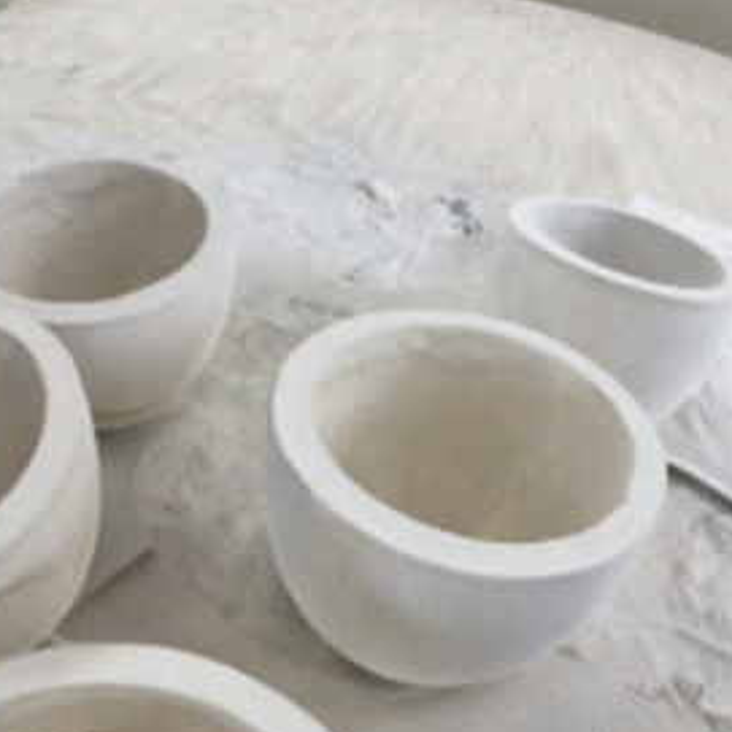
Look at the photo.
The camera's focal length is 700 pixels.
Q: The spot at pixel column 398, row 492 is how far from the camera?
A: 499 mm.
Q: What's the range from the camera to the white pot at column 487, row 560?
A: 291 mm.
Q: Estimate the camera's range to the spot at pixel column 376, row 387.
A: 469 mm.
